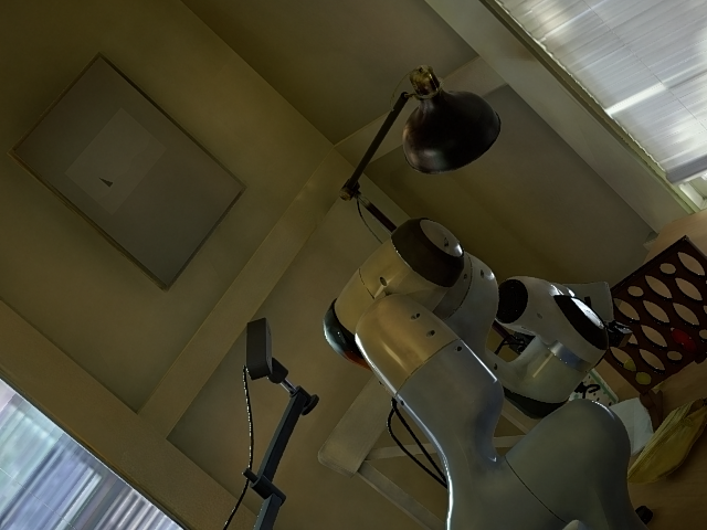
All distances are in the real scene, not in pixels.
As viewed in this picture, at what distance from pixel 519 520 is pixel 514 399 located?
46.9 centimetres

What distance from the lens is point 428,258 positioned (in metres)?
1.77

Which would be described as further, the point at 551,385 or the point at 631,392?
the point at 631,392

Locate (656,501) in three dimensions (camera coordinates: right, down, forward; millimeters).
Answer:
(494, 386, 2302)

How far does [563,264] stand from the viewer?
344.1cm

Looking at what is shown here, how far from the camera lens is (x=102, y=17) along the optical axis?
3.32 meters

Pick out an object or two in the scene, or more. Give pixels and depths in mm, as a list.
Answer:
- brown game rack (669, 253): 2330 mm
- chair (359, 443): 3234 mm

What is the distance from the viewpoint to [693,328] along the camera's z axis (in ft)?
7.86

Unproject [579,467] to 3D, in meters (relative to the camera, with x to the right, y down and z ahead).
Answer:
(0.260, 0.233, 1.624)

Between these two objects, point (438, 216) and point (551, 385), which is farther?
point (438, 216)

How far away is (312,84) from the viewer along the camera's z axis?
3.42 m

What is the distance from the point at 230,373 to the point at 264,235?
355mm

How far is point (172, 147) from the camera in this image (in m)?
3.31

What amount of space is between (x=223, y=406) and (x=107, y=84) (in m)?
0.79

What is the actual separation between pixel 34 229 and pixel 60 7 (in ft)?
1.78

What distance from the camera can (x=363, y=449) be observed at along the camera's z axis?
3.23 m

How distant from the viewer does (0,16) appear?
318.6cm

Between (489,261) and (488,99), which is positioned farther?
(489,261)
